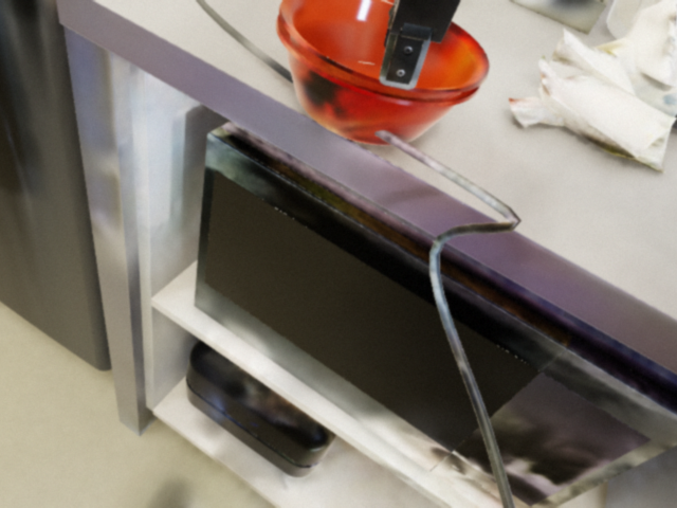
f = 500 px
Question: what's the gap in depth from the microwave door at (328, 255) to pixel (188, 257)
Reply in plain English.
Answer: 24.3 centimetres behind.

Question: From where this photo was taken, how far away is the crumpled white cloth at (608, 96)? Reply in plain English.
Answer: Looks like 46.4 centimetres.

Question: What's nearer the camera in this picture, pixel (398, 264) or pixel (380, 97)? Reply in plain English.
Answer: Pixel (380, 97) is closest.

Question: Next, the distance between the microwave door at (328, 255) and the crumpled white cloth at (608, 96). Reply in plain English.
Answer: About 30.0 centimetres, straight-line.

Question: What's nearer the camera in this picture, pixel (205, 393) or pixel (468, 484)? Reply in plain English.
Answer: Pixel (468, 484).

